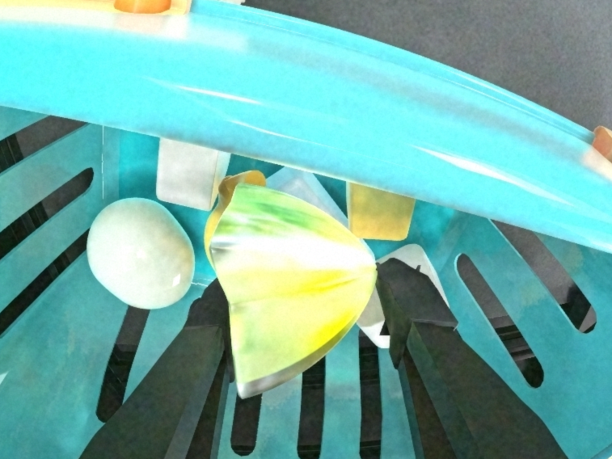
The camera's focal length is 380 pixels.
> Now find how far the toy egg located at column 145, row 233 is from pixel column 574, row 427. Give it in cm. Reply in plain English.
Straight-line distance, pixel column 574, row 427 to the toy egg located at column 145, row 233: 18.5 cm.
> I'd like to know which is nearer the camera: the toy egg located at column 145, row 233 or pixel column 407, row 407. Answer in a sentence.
For the toy egg located at column 145, row 233 versus pixel column 407, row 407, closer to the camera is pixel column 407, row 407.
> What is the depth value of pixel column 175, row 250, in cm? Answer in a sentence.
The photo places pixel column 175, row 250 at a depth of 15.9 cm.
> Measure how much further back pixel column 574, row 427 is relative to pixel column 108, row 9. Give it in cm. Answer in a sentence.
Taking pixel column 108, row 9 as the reference, pixel column 574, row 427 is farther away by 7.6 cm.
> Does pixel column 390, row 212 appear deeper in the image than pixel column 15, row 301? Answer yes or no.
no
